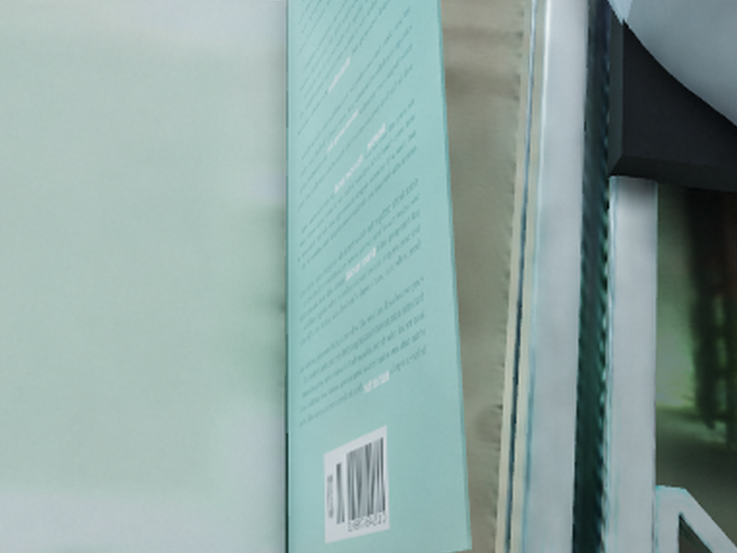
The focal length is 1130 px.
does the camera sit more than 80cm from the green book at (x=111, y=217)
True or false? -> false
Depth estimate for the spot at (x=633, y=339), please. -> 33.7cm
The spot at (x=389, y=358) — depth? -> 32.1cm
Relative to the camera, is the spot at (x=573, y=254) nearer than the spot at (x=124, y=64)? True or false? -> true
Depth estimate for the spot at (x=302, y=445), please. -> 39.9cm
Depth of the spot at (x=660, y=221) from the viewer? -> 39.1cm
